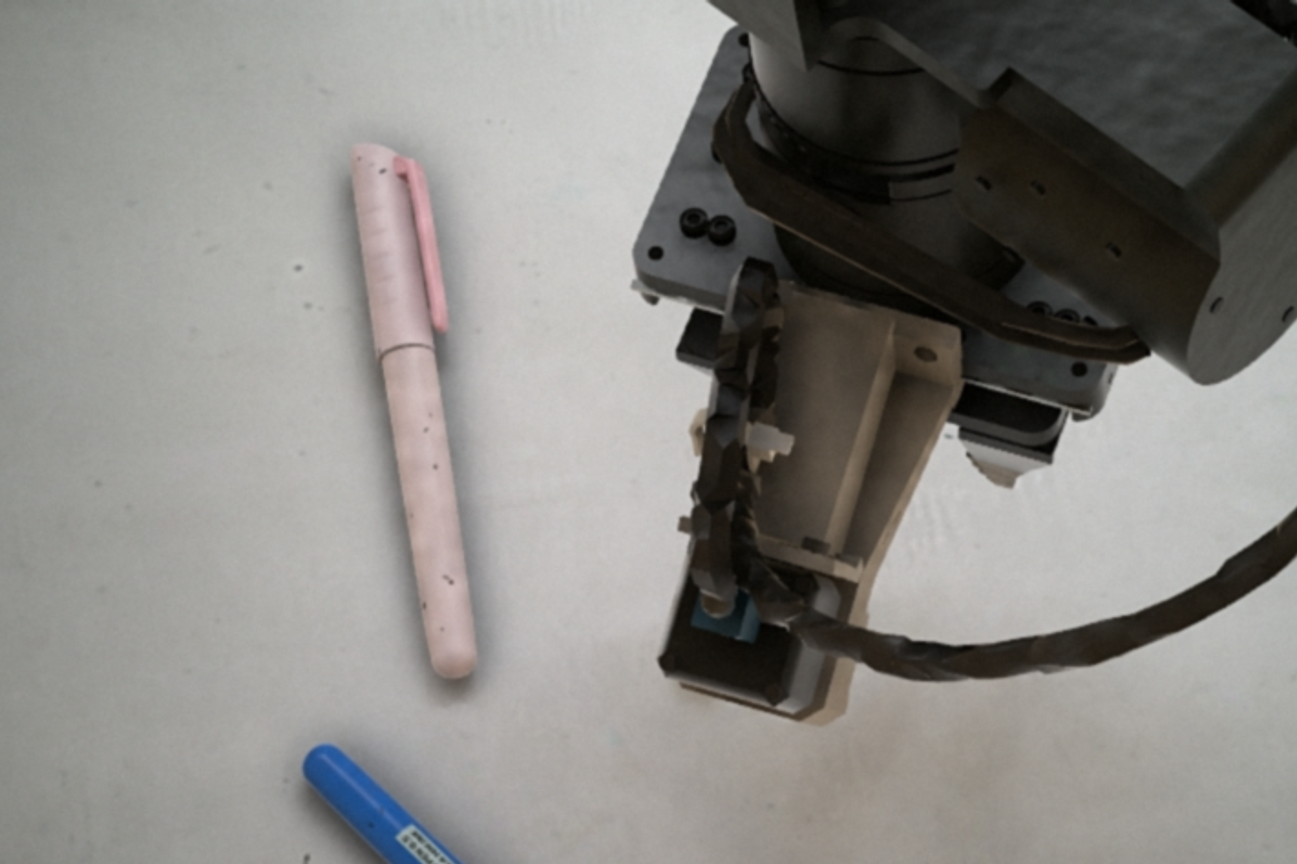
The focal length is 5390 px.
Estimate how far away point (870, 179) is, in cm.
106.5
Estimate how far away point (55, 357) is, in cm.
127.1
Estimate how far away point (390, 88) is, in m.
1.296
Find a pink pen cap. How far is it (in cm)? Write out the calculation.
Position in the image: (377, 236)
Edge pixels: (363, 254), (436, 244)
Apparent span = √((436 − 363)² + (254 − 244)²) = 74 px
Physical span ≈ 1.7 cm
Depth = focal length × physical span ÷ apparent span = 5390 × 1.7 ÷ 74 = 123.8 cm
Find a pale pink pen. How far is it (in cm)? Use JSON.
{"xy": [415, 371], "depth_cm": 125.2}
